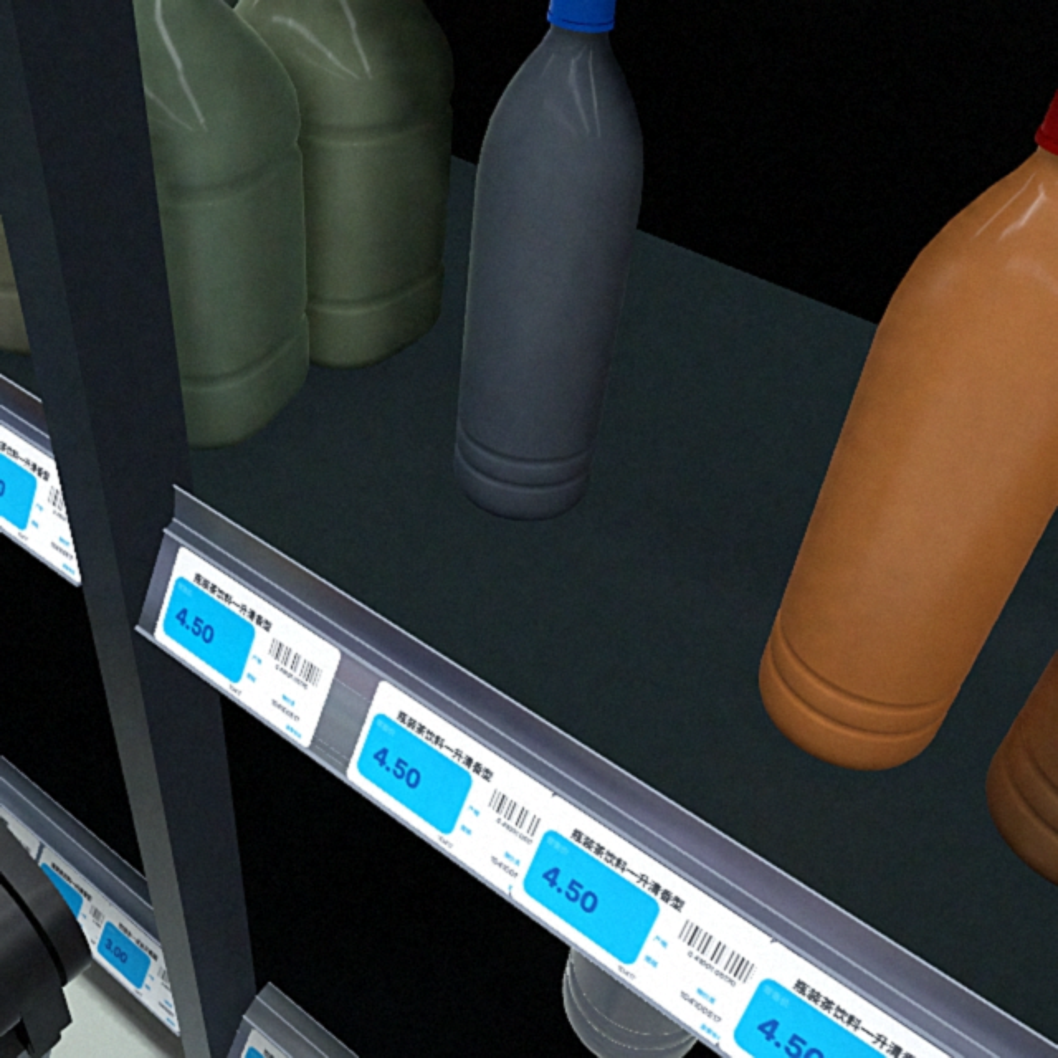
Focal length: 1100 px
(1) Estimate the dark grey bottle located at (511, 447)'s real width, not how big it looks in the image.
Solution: roughly 55 millimeters
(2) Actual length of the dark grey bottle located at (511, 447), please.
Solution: roughly 177 millimeters
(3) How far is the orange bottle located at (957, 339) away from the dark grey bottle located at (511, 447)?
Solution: roughly 184 millimeters
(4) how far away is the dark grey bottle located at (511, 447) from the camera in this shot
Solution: roughly 413 millimeters
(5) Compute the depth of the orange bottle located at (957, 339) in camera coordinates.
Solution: roughly 266 millimeters
